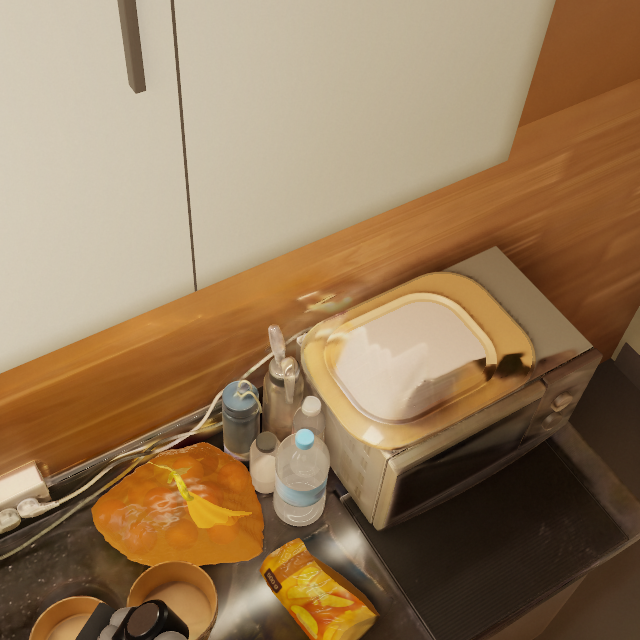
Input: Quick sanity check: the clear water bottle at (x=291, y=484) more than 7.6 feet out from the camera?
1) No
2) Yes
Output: 1
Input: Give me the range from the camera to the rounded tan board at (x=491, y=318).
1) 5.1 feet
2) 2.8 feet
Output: 1
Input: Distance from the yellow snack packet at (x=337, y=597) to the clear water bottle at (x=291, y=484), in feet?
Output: 0.6 feet.
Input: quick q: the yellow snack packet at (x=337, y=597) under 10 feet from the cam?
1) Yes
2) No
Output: 1
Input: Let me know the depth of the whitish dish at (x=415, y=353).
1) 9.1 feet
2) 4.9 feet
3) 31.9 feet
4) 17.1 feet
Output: 2
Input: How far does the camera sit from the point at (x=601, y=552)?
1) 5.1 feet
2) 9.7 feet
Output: 1
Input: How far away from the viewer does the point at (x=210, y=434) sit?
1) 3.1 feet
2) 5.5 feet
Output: 2
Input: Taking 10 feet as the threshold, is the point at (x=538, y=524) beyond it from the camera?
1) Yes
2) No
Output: 2
